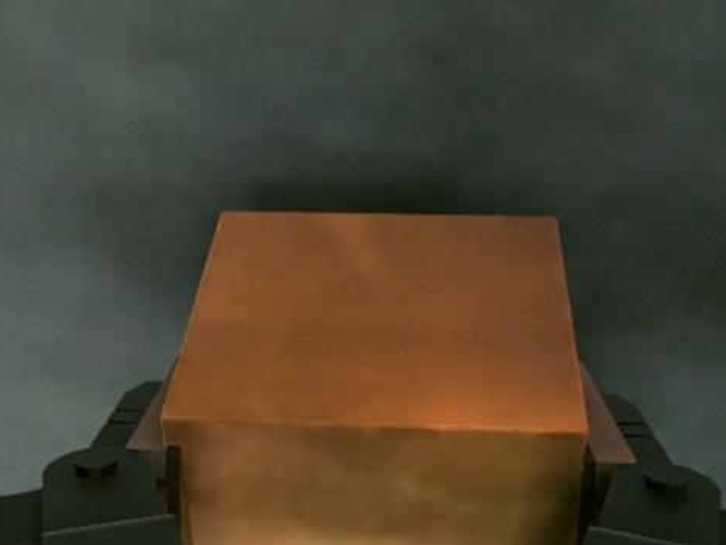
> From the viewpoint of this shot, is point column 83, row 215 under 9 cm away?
No
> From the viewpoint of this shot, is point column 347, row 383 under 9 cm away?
No
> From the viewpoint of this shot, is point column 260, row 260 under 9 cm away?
No
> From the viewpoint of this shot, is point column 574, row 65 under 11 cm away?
No
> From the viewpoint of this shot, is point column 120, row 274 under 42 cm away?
Yes
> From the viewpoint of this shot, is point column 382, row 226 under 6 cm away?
No
